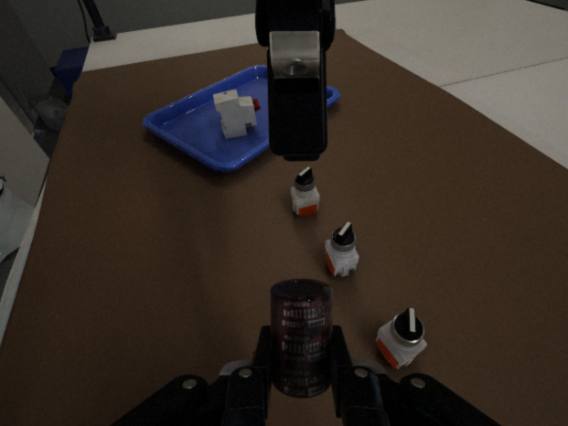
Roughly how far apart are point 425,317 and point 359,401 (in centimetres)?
27.1

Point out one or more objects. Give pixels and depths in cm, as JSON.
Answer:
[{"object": "white stepped block", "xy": [230, 110], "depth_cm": 53.8}, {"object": "white switch", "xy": [406, 341], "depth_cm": 25.4}]

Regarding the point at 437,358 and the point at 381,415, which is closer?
the point at 381,415

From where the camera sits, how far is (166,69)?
823mm

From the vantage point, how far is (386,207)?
17.26 inches

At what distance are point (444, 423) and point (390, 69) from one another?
2.712 ft

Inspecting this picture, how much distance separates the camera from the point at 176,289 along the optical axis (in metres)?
0.37

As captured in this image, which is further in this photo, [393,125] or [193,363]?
[393,125]

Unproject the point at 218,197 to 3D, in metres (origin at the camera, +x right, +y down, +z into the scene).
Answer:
(-0.102, -0.025, 0.476)

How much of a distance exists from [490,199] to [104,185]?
1.987 feet

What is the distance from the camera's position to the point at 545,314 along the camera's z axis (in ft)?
1.04

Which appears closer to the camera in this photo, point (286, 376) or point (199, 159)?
point (286, 376)

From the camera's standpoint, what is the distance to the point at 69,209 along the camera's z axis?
1.565ft

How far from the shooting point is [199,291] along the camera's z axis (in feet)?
1.21

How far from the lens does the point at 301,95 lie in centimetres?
10.9

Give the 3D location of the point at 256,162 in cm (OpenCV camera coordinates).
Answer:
(-4.7, -8.9, 52.9)

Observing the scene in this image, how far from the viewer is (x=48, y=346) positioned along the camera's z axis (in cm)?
33.6

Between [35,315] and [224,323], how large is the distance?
8.64 inches
